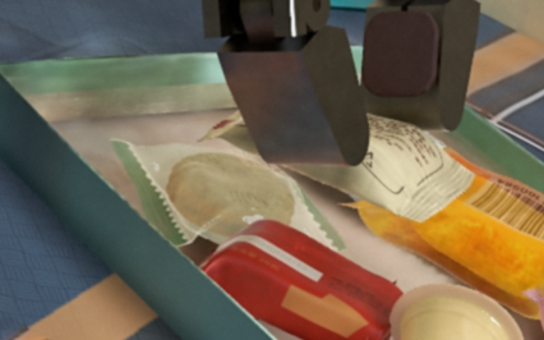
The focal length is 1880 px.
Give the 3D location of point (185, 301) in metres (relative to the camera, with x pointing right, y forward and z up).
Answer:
(-0.030, 0.663, -0.046)

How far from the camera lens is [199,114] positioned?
2.741 ft

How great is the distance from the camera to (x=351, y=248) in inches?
30.23

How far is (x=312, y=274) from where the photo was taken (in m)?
0.698

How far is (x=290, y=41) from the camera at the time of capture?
0.611m

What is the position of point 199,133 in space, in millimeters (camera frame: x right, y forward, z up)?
(-31, 818, 16)

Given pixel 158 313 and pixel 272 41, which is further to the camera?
pixel 158 313

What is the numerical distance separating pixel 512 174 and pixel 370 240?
0.339ft

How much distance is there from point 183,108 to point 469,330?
21.7cm

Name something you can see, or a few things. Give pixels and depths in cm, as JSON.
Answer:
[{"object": "red snack pack", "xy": [335, 298], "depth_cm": 68.6}]

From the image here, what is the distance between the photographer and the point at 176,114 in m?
0.828

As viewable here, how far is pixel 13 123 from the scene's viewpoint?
734 mm

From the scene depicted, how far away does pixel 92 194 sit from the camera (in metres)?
0.696

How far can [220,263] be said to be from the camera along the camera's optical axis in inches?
27.03

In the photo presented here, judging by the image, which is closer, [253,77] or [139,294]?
[253,77]

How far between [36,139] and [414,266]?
0.165 metres

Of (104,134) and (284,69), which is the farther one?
(104,134)
